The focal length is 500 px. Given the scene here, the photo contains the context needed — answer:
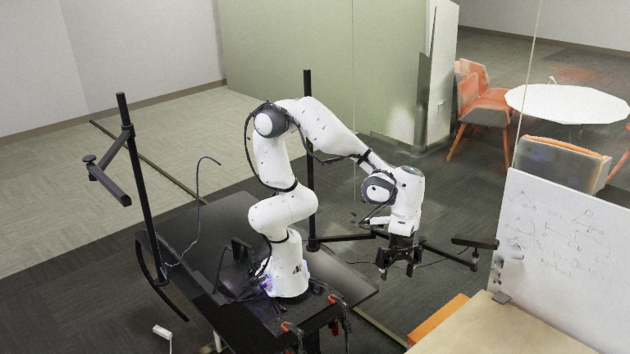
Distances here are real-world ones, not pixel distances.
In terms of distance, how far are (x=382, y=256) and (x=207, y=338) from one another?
5.784 feet

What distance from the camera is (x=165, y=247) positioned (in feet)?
7.264

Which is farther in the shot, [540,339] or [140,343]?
[140,343]

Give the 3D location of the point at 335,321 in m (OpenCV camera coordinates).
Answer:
(0.076, 0.550, 1.908)

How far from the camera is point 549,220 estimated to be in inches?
68.53

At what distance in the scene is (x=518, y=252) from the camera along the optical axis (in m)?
1.882

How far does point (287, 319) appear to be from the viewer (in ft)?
5.853

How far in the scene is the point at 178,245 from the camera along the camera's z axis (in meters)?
2.227

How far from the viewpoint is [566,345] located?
1761mm

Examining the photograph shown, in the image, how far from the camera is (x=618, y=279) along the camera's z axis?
5.330 feet

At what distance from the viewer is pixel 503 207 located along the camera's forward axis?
186.6cm

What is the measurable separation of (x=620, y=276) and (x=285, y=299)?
113.1 cm

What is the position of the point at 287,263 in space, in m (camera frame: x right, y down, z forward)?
(-0.097, 0.305, 1.774)

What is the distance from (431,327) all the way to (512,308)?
1.207 feet

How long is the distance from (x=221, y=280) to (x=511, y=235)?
44.38 inches

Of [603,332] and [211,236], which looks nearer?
[603,332]

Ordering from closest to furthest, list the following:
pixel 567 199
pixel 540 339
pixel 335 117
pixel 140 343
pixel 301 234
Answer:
1. pixel 335 117
2. pixel 567 199
3. pixel 540 339
4. pixel 301 234
5. pixel 140 343

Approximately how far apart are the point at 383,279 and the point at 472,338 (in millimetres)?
538

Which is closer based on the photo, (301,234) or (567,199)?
(567,199)

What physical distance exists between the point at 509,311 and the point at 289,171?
1008 mm

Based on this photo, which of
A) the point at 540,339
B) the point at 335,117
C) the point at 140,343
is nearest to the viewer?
the point at 335,117

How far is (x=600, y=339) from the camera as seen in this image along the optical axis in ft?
5.735

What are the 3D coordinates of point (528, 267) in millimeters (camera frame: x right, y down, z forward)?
(795, 337, 1871)
